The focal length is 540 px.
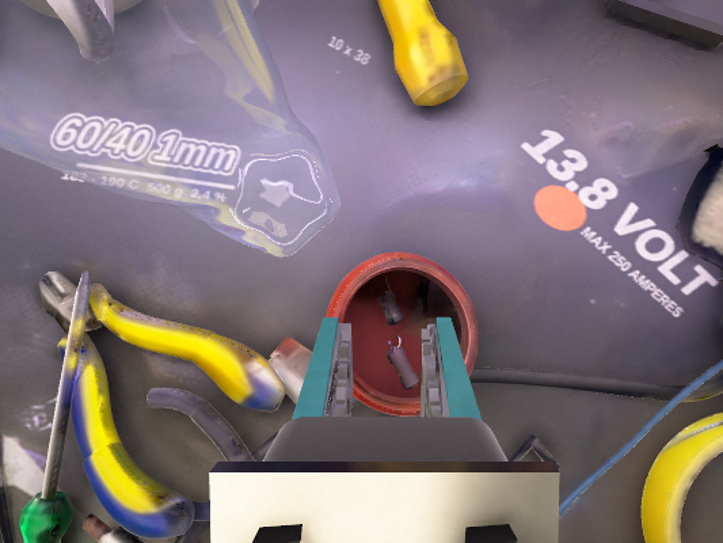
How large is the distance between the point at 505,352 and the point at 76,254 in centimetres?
19.3

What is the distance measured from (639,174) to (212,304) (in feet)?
0.643

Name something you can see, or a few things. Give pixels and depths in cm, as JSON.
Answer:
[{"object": "small resistor", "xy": [403, 369], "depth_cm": 20.5}, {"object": "yellow tape roll", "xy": [716, 429], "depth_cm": 20.7}, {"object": "grey resistor", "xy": [392, 308], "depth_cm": 20.7}]

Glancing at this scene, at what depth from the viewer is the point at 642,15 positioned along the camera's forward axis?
0.226m

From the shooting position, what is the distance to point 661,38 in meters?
0.233

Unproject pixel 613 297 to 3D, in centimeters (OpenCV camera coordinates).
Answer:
(10.9, 1.1, 22.7)

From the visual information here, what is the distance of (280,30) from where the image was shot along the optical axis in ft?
0.802

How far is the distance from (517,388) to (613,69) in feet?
0.484

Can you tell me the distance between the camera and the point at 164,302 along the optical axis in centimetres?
24.0

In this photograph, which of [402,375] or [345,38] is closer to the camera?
[402,375]

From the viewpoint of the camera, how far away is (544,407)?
0.740 ft

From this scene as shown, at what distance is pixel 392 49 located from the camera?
0.789ft

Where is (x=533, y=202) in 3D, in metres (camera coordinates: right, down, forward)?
(0.076, -0.030, 0.232)

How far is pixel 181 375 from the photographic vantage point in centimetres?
23.7

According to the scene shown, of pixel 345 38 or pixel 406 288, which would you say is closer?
pixel 406 288

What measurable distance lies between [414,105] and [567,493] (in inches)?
7.10

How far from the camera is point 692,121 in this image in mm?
229
